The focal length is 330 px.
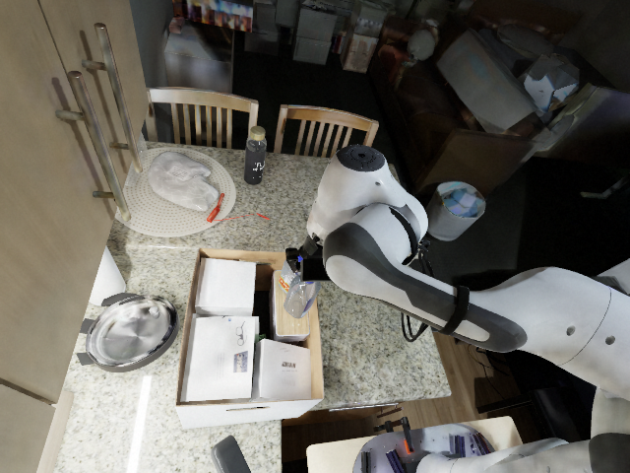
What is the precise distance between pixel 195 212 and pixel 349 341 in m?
0.685

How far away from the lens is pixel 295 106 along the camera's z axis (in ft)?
4.781

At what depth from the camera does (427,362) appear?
113.3 cm

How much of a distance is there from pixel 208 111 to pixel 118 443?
123.0cm

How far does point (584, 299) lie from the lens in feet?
1.169

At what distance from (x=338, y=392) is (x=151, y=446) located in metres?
0.520

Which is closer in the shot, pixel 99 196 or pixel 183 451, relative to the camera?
pixel 99 196

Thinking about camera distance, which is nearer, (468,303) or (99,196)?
(468,303)

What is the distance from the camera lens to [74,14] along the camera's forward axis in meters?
0.362

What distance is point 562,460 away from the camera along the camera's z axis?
1.692 ft

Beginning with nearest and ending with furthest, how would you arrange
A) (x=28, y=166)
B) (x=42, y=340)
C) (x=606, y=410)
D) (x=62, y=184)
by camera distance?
(x=28, y=166) < (x=42, y=340) < (x=62, y=184) < (x=606, y=410)

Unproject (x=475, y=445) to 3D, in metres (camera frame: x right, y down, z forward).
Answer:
(0.480, 0.624, 0.980)

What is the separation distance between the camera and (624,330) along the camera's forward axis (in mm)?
336

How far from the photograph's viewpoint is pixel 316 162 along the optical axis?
4.660ft

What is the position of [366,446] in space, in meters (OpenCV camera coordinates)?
(0.144, 0.586, 0.918)

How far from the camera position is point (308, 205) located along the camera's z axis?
1.266m

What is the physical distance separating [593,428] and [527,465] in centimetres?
22.8
